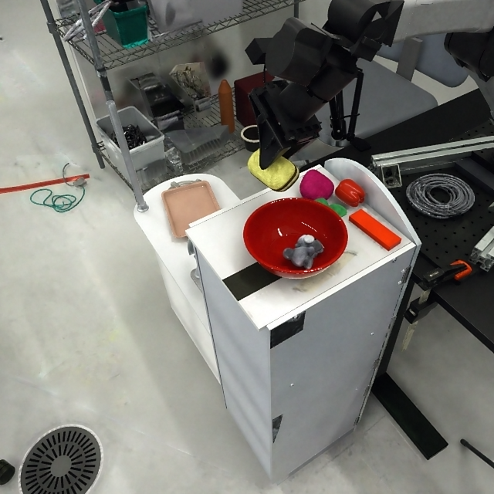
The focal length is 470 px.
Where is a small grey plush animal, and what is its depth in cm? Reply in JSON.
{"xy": [299, 259], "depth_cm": 72.0}
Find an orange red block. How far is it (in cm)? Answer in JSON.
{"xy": [362, 221], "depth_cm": 78.4}
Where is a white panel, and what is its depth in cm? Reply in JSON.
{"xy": [350, 168], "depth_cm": 83.2}
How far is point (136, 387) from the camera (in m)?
1.493
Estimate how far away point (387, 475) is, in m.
1.288
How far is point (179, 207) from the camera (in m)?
1.373
